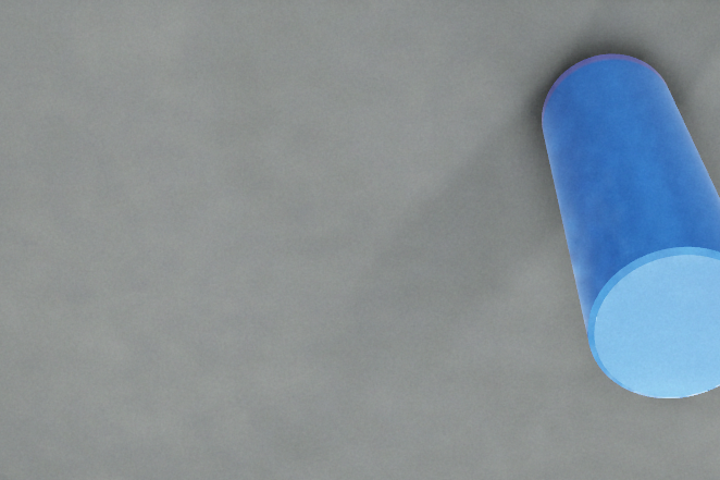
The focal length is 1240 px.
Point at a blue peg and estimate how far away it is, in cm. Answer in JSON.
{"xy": [699, 284], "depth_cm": 10.9}
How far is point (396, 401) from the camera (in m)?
0.179
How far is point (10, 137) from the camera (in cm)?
15.7
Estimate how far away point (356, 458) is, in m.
0.184
